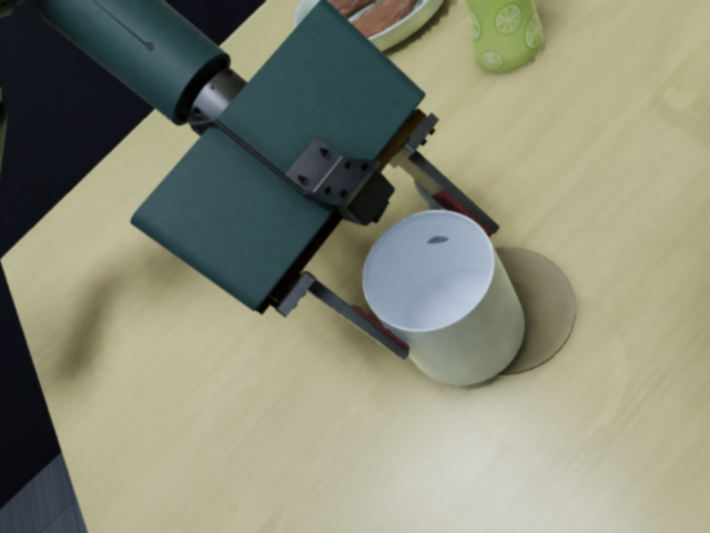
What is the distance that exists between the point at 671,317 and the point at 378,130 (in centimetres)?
22.0

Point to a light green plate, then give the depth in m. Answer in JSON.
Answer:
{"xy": [386, 41], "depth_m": 0.530}

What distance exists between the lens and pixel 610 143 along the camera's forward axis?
37.3 cm

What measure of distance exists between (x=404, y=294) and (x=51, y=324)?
46.3 cm

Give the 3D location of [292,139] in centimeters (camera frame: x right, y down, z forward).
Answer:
(-3.2, -6.5, 24.0)

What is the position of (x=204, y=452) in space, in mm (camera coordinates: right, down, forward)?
(-125, 154, 395)

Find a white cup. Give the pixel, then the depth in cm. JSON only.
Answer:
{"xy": [432, 285], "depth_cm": 36.0}

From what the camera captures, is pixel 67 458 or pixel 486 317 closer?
pixel 486 317

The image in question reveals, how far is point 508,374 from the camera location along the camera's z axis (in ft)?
1.052

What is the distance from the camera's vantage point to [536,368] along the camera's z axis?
1.038 ft

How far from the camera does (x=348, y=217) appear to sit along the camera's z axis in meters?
0.230

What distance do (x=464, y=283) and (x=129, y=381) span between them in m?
0.343

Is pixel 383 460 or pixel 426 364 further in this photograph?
pixel 383 460

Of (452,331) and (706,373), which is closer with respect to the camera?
(452,331)

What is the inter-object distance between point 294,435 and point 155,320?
0.725 feet

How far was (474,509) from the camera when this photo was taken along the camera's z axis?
0.959 ft

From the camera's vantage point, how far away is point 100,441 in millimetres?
450

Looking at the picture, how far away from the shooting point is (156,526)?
38.0 centimetres

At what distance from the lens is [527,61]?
1.470ft
